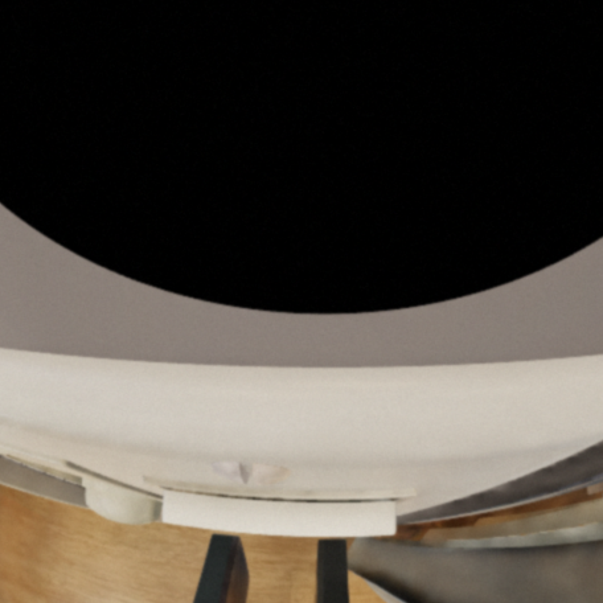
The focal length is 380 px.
* **deeper of the spot at pixel [156, 507] and the switch plate at [302, 419]:** the spot at pixel [156, 507]
* **which farther the spot at pixel [380, 50] vs the spot at pixel [78, 130]:** the spot at pixel [78, 130]
* **the spot at pixel [269, 442] compared to the spot at pixel [189, 538], nearer:** the spot at pixel [269, 442]
* **the spot at pixel [54, 552] → the switch plate at [302, 419] length:** 1550 mm
* **nearest to cam (the spot at pixel [54, 552]|the spot at pixel [414, 52]):** the spot at pixel [414, 52]
* **real distance the spot at pixel [78, 130] to the spot at pixel [269, 442]:** 134 mm
